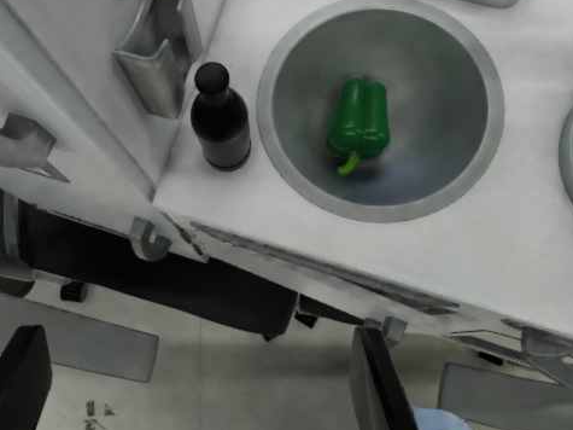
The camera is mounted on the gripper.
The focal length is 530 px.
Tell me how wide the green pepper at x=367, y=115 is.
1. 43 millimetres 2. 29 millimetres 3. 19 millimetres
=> 1
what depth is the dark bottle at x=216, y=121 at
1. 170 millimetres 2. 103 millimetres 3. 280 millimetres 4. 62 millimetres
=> 3
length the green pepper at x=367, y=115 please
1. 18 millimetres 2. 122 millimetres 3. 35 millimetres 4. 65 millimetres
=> 4
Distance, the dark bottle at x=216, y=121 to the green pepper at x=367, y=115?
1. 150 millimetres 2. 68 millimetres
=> 1
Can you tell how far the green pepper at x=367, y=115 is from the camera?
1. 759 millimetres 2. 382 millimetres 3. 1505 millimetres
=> 2
